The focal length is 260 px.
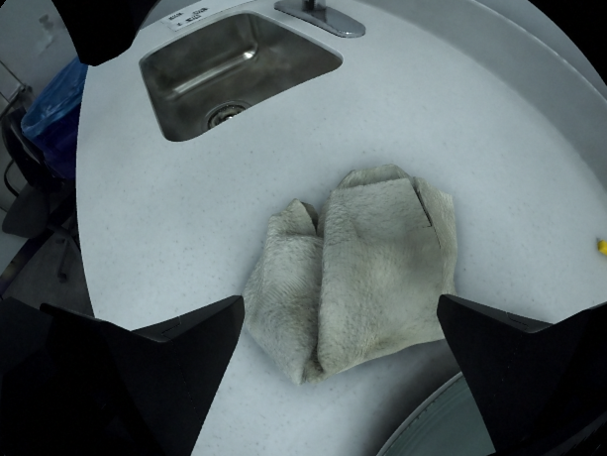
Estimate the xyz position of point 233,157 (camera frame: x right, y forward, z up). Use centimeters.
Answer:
(-6.9, 24.4, 7.0)

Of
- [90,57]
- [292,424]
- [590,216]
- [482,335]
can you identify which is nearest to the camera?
[90,57]

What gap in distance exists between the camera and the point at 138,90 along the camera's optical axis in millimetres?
328

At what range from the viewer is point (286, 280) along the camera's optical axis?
0.155 metres

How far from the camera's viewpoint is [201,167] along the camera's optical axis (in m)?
0.243

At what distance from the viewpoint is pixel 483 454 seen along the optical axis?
113 millimetres

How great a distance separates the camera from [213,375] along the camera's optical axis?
0.248 feet

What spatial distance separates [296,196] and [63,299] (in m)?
1.783

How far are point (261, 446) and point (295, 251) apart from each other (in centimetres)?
14.9

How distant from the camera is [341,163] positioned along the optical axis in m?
0.231

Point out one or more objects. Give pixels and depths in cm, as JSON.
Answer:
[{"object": "beige cloth", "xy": [373, 300], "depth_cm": 14.7}, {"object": "office chair", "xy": [28, 208], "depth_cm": 78.8}, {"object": "faucet", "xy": [342, 26], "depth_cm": 32.8}, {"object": "paper", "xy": [217, 0], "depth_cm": 49.1}]

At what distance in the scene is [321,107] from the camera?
0.862 feet

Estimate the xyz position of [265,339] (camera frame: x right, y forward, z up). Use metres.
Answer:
(-0.023, 0.147, -0.068)

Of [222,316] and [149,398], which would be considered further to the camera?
[222,316]

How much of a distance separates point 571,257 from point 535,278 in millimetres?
75

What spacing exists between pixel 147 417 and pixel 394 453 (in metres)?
0.171

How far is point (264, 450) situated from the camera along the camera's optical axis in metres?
0.141

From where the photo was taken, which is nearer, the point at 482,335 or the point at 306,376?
the point at 482,335
